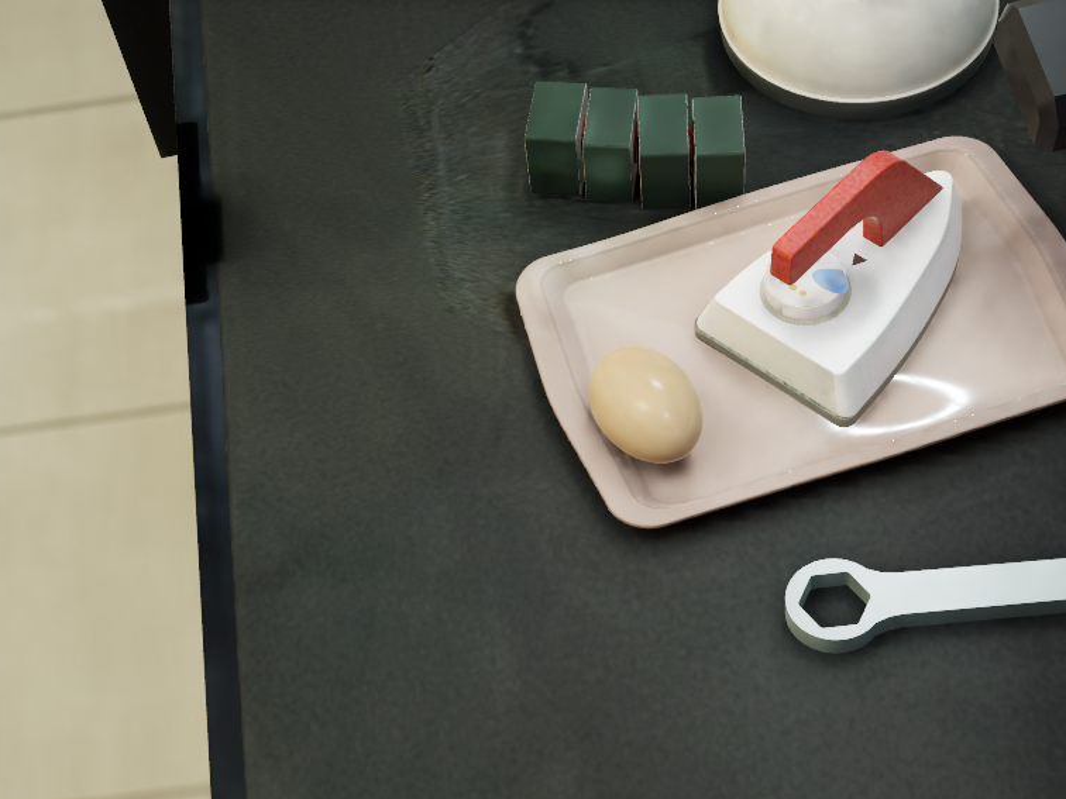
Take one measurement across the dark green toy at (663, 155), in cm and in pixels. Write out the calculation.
Physical size ≈ 5.0 cm
Edge pixels: (661, 94), (666, 208)
Apparent size = √((666 − 661)² + (208 − 94)²) = 114 px
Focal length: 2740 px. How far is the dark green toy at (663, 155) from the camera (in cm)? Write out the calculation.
Depth = focal length × physical size / apparent size = 2740 × 5.0 / 114 = 120.2 cm
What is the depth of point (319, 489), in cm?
112.9
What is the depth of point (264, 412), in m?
1.157
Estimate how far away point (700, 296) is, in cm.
116.3
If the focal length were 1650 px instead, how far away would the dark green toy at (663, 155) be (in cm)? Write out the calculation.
Depth = focal length × physical size / apparent size = 1650 × 5.0 / 114 = 72.4 cm
